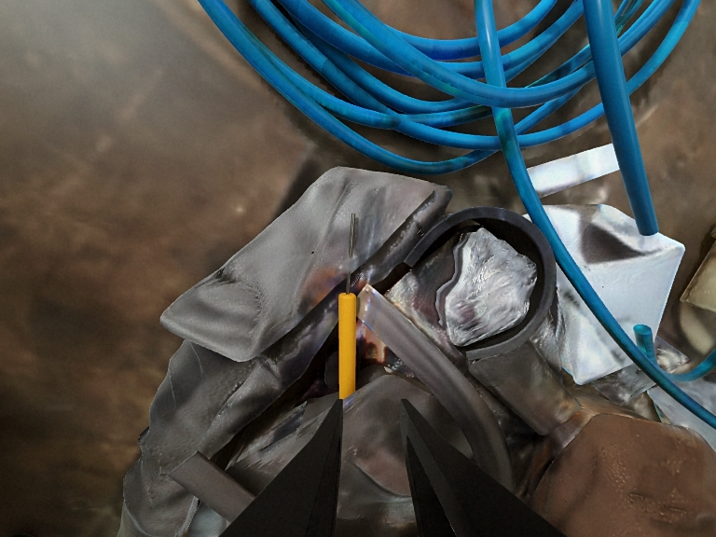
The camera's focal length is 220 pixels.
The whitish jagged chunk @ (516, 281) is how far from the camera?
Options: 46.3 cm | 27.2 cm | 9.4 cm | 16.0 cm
16.0 cm
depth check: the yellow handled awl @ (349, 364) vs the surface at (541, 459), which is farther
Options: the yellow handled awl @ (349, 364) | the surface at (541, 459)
the surface at (541, 459)
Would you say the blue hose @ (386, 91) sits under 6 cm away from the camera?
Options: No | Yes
No
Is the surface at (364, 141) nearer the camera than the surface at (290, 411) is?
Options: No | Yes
Yes
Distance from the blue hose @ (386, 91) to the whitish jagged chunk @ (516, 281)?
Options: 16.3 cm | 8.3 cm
16.3 cm
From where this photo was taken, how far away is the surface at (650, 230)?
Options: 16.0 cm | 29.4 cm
16.0 cm
